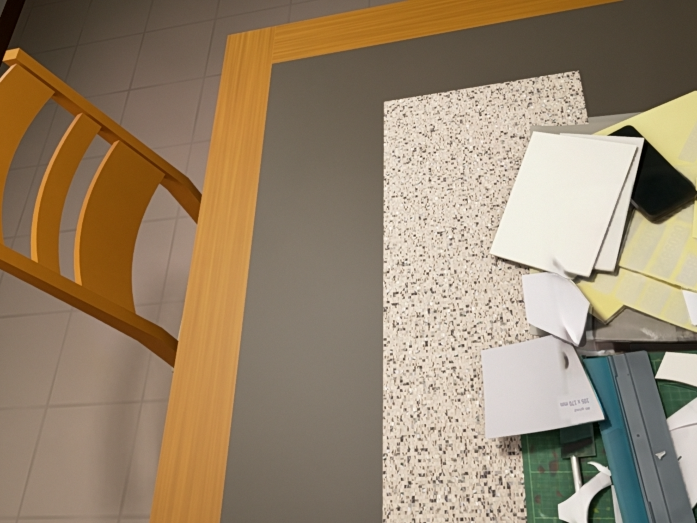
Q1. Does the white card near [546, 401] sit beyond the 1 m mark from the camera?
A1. no

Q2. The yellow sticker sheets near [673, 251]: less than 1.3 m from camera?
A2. yes

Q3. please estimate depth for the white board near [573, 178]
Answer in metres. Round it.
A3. 0.95 m

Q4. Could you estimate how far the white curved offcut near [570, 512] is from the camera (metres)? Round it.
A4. 0.76 m

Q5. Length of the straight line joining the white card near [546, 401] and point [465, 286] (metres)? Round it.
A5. 0.19 m

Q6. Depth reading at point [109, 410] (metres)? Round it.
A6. 1.84 m

